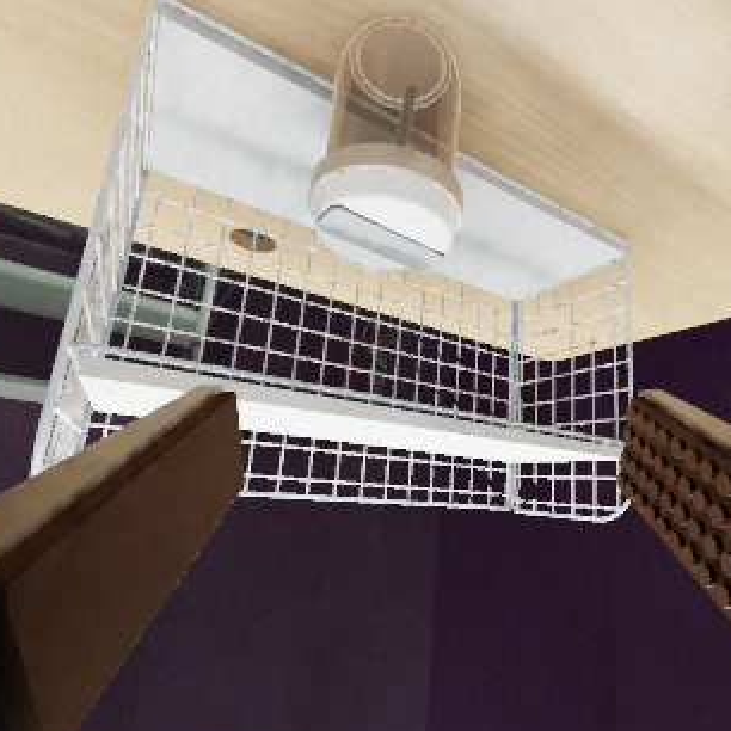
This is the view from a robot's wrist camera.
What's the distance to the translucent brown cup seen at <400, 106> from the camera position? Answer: Approximately 22.9 centimeters
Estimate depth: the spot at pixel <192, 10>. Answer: Approximately 27.0 centimeters
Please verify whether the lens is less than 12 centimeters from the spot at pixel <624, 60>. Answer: Nope
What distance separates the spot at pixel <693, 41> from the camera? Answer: Approximately 23.0 centimeters
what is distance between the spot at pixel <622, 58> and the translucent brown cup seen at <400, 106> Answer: Approximately 13.5 centimeters
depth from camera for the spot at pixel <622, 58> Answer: Approximately 24.7 centimeters
